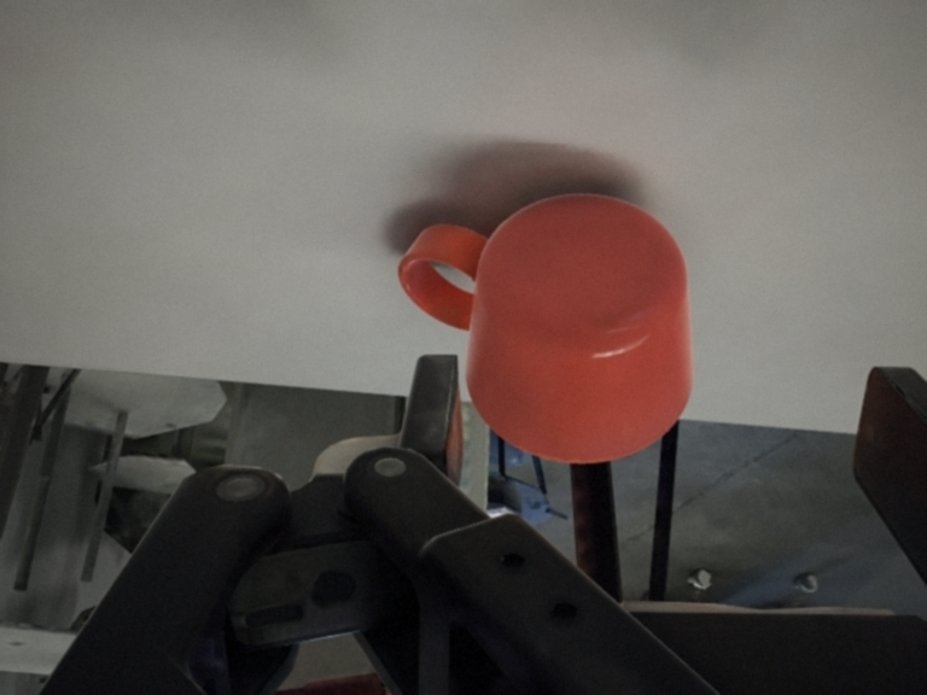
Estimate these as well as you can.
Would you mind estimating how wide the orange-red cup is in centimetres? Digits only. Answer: 5.4
